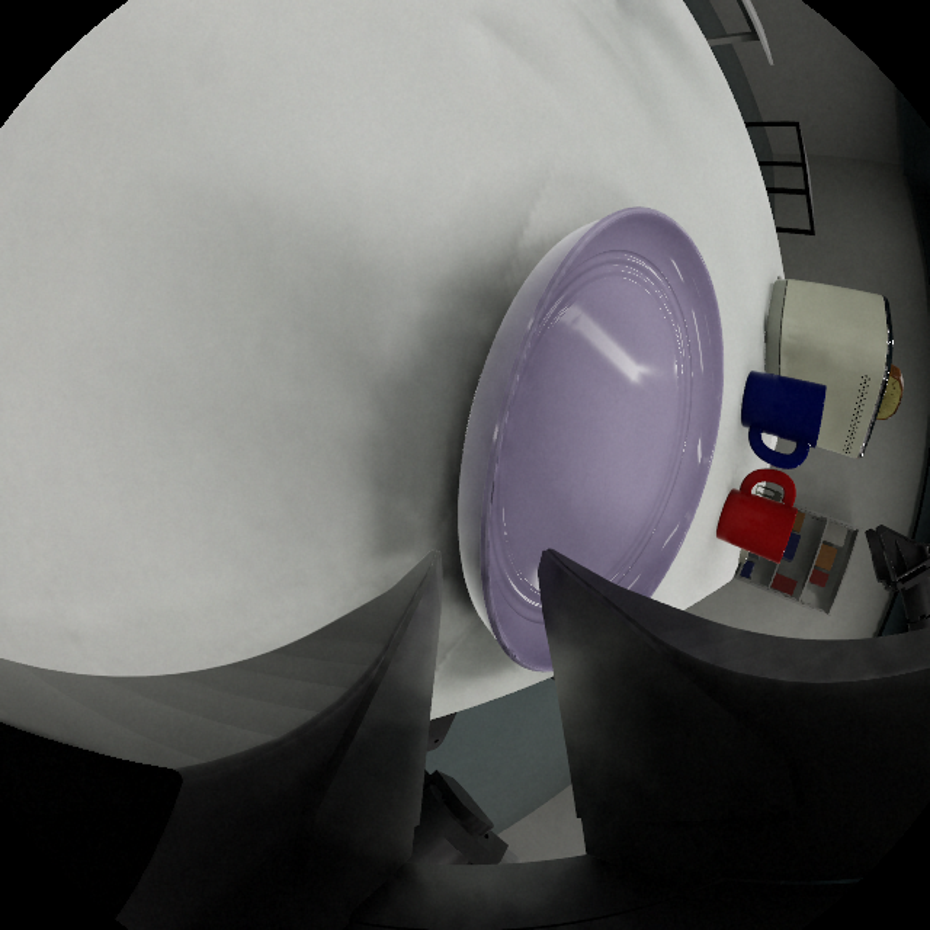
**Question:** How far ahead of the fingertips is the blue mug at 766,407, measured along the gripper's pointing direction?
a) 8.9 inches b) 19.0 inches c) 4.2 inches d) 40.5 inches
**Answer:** a)

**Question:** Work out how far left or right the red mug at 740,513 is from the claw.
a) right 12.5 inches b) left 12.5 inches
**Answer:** a)

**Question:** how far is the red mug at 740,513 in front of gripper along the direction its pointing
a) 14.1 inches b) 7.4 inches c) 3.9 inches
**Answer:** b)

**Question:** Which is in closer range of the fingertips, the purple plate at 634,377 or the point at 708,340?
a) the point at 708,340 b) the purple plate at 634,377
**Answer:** b)

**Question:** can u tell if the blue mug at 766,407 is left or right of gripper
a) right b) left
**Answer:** a)

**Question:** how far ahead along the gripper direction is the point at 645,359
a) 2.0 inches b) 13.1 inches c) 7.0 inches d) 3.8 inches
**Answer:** d)

